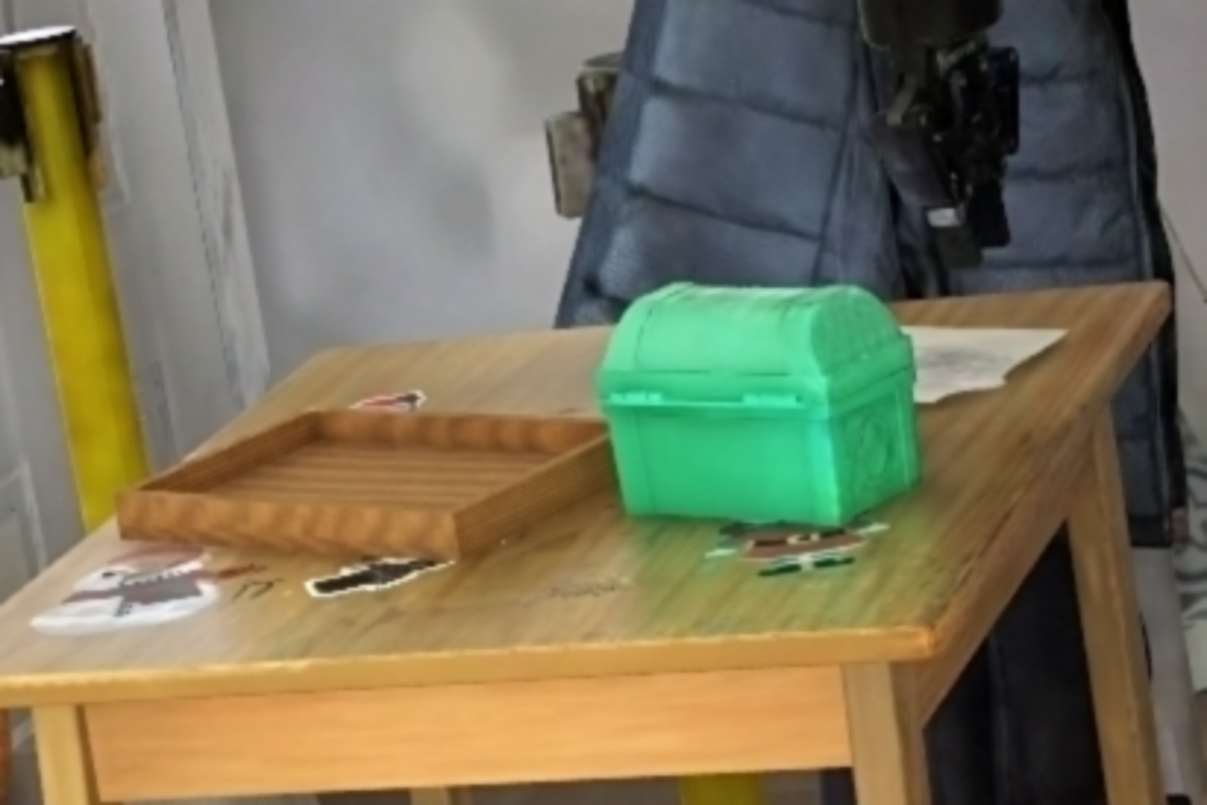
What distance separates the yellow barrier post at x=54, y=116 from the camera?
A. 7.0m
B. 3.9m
B.
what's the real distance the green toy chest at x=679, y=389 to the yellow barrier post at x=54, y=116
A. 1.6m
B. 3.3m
A.
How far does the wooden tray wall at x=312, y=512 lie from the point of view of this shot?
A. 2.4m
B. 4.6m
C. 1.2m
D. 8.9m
A.
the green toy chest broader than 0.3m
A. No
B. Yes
A.
